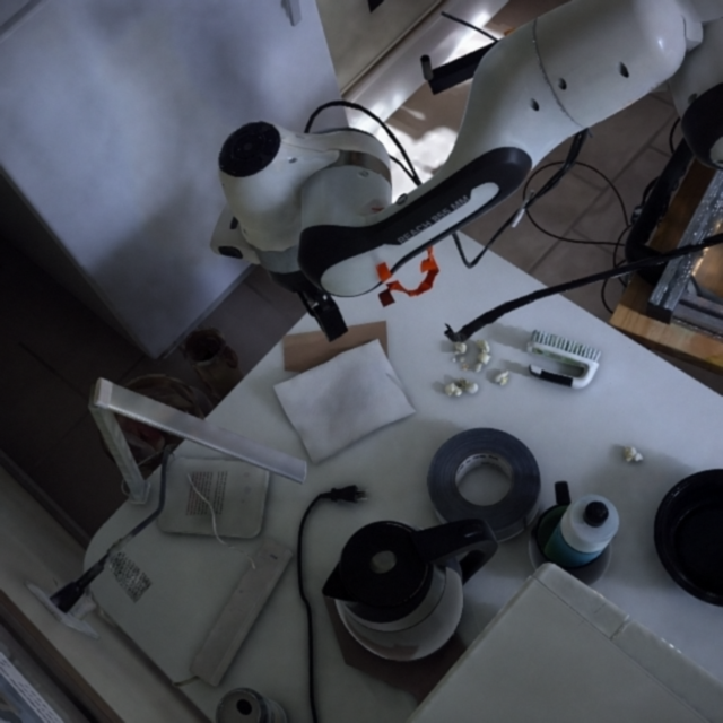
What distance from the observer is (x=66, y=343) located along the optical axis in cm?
254.6

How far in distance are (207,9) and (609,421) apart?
1092 mm

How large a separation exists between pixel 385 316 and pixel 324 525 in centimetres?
34.7

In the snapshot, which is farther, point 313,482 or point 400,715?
point 313,482

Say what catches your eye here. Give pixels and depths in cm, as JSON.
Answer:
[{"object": "white power strip", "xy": [212, 669], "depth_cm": 132.1}, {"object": "gray tape", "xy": [499, 516], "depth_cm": 133.2}, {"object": "white desk lamp", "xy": [234, 493], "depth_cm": 145.0}, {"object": "electric kettle", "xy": [409, 594], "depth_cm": 113.5}, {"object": "black power cord", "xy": [349, 495], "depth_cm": 141.1}, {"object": "white napkin", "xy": [357, 402], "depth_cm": 148.2}]

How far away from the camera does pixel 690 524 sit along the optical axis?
1327mm

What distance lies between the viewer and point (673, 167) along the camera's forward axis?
1.543m

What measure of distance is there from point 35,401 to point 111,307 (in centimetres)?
46.5

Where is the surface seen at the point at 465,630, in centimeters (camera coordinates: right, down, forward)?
(13.9, 35.9, 131.9)

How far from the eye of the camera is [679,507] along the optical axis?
1322 mm

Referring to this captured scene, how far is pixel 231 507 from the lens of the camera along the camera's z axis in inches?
56.72

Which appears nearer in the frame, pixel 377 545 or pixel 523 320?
pixel 377 545

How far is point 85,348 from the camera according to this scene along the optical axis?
2.530 m

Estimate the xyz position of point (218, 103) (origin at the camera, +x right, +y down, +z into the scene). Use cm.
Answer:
(-29.5, -53.2, 204.3)

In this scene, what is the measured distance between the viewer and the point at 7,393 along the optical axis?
250.8 cm

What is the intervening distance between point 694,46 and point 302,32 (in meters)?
1.386

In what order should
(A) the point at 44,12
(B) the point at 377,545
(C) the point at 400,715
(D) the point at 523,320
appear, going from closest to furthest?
1. (B) the point at 377,545
2. (C) the point at 400,715
3. (D) the point at 523,320
4. (A) the point at 44,12

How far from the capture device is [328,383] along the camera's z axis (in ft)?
4.943
